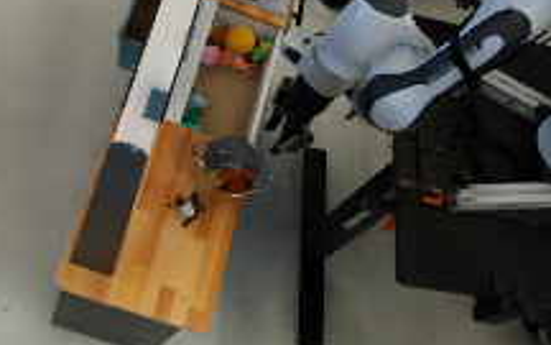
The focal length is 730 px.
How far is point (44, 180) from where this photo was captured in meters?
1.947

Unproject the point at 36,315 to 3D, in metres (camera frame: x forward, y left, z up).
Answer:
(1.800, 0.610, -0.365)

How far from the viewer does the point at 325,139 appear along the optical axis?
2.304 meters

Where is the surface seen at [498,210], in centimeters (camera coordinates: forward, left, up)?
(149.9, -43.3, -7.9)

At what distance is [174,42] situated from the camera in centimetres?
101.1

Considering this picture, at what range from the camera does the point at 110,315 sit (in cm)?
157.8

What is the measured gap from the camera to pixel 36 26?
2118mm

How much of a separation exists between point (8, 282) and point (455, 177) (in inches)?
43.84

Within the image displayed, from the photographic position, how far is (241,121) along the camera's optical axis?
164.8cm

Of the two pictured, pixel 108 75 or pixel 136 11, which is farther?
pixel 108 75

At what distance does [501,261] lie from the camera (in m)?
1.466

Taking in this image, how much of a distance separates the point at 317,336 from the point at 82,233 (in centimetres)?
100.8

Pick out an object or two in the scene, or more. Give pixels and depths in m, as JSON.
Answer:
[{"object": "steel pot", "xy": [233, 154], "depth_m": 1.510}]

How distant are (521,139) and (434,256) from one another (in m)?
0.347

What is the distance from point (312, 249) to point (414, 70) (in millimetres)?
1055

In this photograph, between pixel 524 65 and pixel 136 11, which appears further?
pixel 524 65

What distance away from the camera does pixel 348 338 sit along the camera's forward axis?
2.072m

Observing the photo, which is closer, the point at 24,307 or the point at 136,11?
the point at 136,11
